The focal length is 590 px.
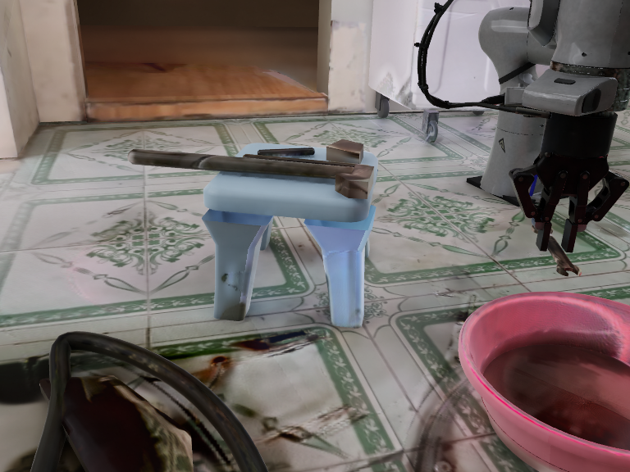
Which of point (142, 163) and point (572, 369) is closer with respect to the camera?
point (572, 369)

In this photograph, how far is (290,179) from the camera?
0.839m

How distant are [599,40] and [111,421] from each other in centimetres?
63.9

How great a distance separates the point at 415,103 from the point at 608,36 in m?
1.009

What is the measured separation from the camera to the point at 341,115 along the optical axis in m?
1.976

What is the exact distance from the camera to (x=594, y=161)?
2.250 ft

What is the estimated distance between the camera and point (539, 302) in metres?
0.737

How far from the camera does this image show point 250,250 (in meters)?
0.786

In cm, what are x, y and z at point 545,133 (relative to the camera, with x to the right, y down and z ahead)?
(26.9, -11.9, 68.7)

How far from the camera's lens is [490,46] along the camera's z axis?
1.236 meters

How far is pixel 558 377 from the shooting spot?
68.5 centimetres

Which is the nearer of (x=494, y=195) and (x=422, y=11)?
(x=494, y=195)

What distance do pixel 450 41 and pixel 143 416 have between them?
4.219 ft

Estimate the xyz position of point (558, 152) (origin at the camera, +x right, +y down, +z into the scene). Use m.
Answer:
(0.277, -0.096, 0.670)

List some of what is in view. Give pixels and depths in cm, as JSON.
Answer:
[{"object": "wrench", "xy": [561, 257], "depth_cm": 71.2}, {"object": "short dark rod", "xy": [285, 152], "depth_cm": 92.4}, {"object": "black tire", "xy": [251, 457], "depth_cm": 54.3}, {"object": "light blue plastic stool", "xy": [236, 262], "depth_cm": 79.4}]

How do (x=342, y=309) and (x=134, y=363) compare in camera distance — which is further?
(x=342, y=309)

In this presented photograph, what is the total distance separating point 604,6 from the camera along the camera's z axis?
593 mm

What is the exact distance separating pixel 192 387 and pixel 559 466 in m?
0.376
